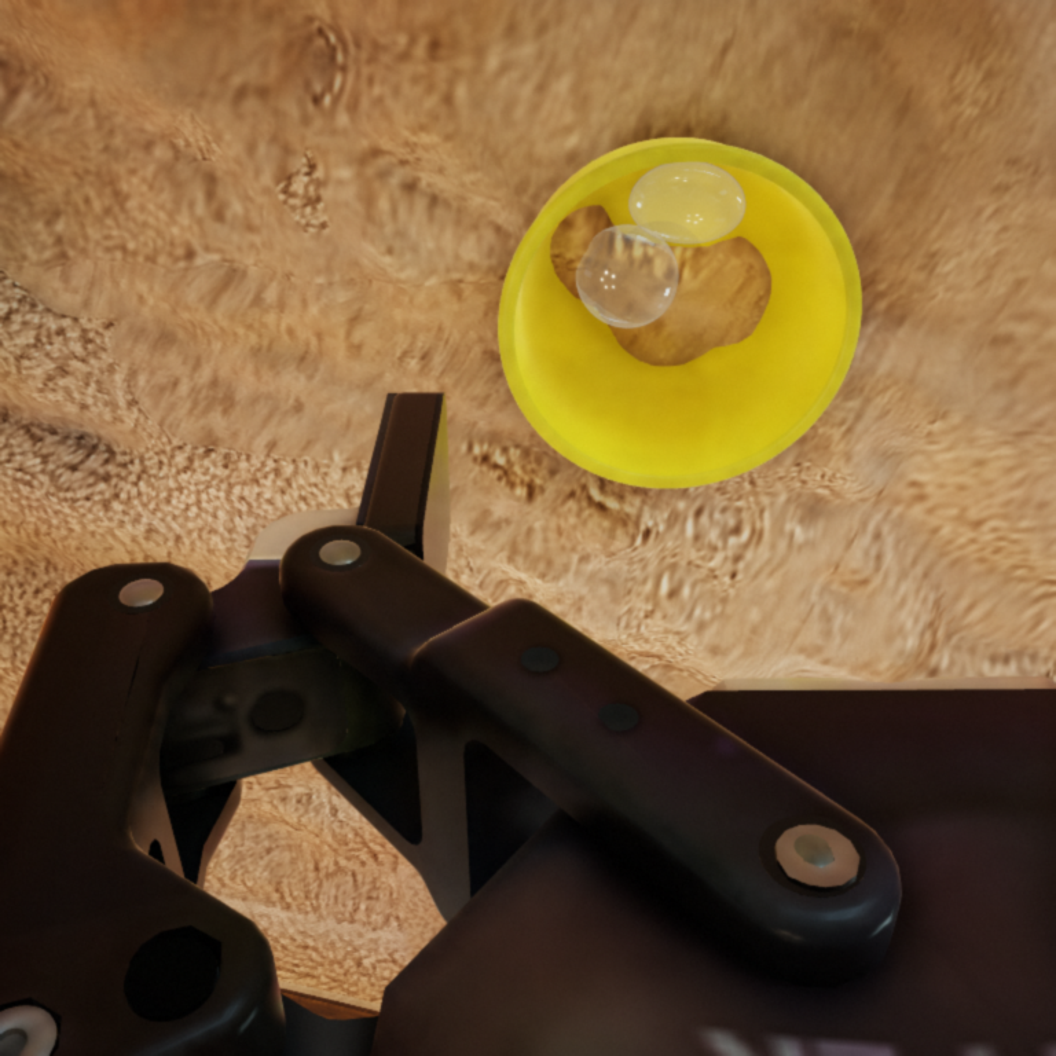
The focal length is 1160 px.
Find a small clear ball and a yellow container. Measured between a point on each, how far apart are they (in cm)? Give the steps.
Small clear ball: at (623, 261), depth: about 21.0 cm
Yellow container: at (721, 422), depth: about 21.5 cm
Offset across the image: about 3.4 cm
Depth offset = 21.5 - 21.0 = 0.5 cm
Total distance = sqrt(offset across the image^2 + depth offset^2) = sqrt(3.4^2 + 0.5^2) = 3.4 cm
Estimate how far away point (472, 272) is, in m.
0.21
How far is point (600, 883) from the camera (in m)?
0.08
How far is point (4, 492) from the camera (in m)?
0.24
